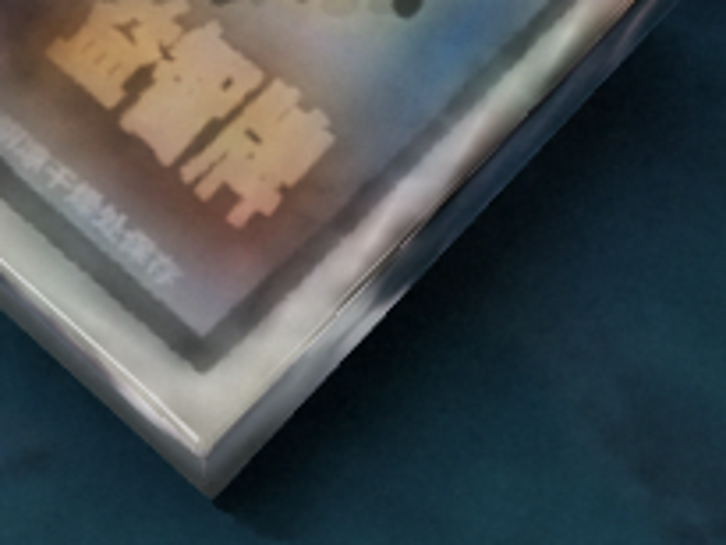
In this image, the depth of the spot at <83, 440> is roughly 15.4 cm.
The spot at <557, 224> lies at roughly 17.8 cm from the camera.
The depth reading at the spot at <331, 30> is 15.0 cm.
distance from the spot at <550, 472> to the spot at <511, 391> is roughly 1.1 cm
